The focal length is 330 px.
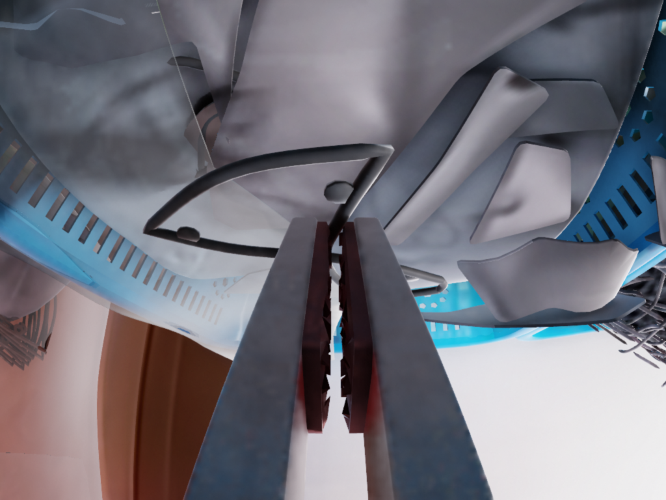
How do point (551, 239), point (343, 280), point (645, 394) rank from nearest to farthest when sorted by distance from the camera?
point (343, 280)
point (551, 239)
point (645, 394)

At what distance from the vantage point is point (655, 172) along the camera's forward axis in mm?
48

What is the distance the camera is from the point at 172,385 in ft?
0.73

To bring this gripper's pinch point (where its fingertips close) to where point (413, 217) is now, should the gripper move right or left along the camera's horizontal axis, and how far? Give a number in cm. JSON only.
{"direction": "right", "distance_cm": 2.2}

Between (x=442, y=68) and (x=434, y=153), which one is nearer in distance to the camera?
(x=442, y=68)

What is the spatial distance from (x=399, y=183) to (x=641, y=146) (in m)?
0.08

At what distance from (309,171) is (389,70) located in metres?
0.04

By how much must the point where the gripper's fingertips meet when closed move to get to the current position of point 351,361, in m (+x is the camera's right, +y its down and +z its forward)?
(0.002, 0.011, -0.037)

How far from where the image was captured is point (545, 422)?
0.21 meters

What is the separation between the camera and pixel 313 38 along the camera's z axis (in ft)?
0.17

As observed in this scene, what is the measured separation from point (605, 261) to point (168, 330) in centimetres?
27.6

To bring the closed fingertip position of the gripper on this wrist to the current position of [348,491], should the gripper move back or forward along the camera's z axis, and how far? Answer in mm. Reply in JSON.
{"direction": "forward", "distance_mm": 132}

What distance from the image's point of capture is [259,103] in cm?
6.2

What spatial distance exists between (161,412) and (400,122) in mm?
256

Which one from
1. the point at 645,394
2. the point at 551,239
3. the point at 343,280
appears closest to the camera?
the point at 343,280

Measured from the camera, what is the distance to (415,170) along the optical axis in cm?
9.7

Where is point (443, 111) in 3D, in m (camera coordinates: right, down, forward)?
(0.029, -0.037, 0.080)

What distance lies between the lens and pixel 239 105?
0.201 ft

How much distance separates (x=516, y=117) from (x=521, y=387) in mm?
238

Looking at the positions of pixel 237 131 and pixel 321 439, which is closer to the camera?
pixel 237 131

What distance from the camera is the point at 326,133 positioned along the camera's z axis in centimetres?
7.3

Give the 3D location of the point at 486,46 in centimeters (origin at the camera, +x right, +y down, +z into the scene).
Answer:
(3.2, -4.3, 5.6)

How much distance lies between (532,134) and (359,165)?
4.4 cm

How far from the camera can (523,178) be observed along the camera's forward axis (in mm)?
71

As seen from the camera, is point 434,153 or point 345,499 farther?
point 345,499

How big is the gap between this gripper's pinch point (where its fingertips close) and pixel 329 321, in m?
0.03

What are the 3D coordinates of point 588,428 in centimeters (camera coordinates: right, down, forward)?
(21.6, 15.1, 19.5)
